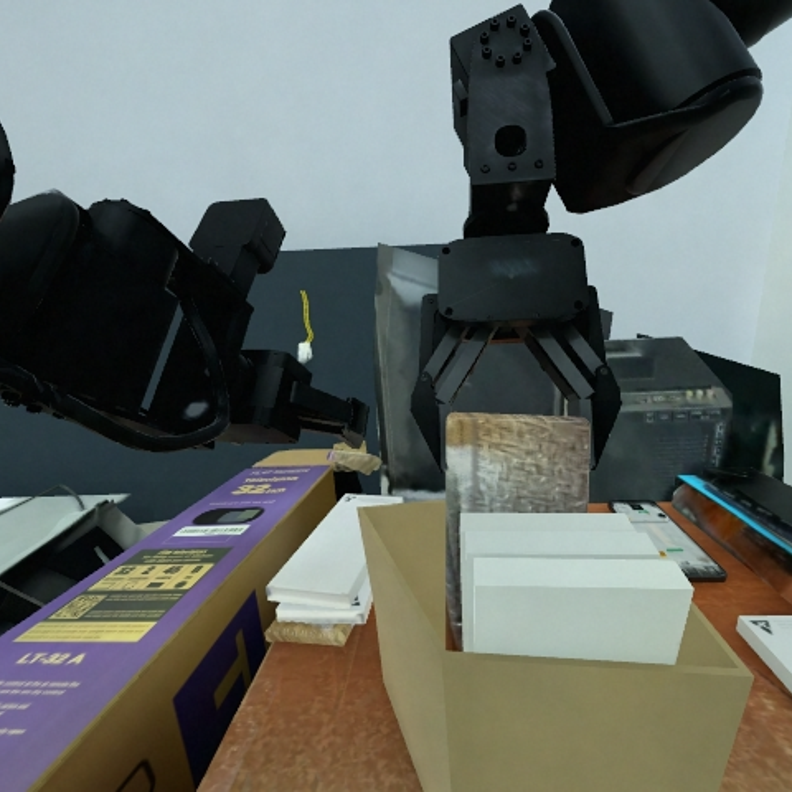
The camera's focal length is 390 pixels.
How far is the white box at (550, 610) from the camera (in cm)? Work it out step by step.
Real span: about 8.4 cm
Endpoints: (473, 609), (687, 612)
Apparent span = sqrt((687 - 473)^2 + (612 - 609)^2) = 214 px
Depth = focal length * real span / apparent span = 390 * 8.4 / 214 = 15.3 cm
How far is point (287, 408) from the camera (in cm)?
27.0
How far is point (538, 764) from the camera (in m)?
0.18
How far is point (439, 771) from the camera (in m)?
0.20
